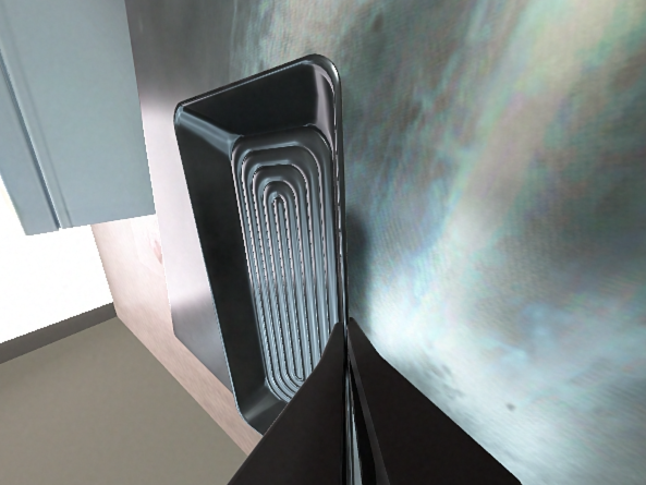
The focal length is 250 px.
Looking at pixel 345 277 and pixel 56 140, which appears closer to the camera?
pixel 345 277

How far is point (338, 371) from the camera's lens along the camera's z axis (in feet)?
0.230

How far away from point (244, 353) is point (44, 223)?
864 mm

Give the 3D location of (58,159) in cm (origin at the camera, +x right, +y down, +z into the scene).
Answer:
(-68.5, -21.5, 66.9)

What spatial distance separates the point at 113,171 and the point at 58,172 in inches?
4.58

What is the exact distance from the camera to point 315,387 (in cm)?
6.4

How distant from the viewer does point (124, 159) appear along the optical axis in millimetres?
778

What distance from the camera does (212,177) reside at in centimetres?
14.1

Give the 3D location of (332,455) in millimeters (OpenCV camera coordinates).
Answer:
(2, 38, 44)

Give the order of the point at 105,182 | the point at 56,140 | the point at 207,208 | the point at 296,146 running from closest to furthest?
the point at 296,146
the point at 207,208
the point at 56,140
the point at 105,182

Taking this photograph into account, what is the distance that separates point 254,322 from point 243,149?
0.362 feet

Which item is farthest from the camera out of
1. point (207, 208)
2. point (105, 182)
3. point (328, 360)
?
point (105, 182)

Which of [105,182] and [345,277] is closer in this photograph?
[345,277]

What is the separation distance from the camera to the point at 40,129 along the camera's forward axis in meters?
0.629

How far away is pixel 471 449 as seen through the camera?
0.040 meters

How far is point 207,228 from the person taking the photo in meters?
0.146

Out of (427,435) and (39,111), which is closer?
(427,435)

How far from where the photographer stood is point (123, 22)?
679 millimetres

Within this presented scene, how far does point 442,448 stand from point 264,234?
0.392 ft

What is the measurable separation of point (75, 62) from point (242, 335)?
88.2 cm

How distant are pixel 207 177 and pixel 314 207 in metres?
0.068

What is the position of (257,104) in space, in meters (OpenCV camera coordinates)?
(-0.027, -0.057, 0.104)

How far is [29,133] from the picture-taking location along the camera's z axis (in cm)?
61.9
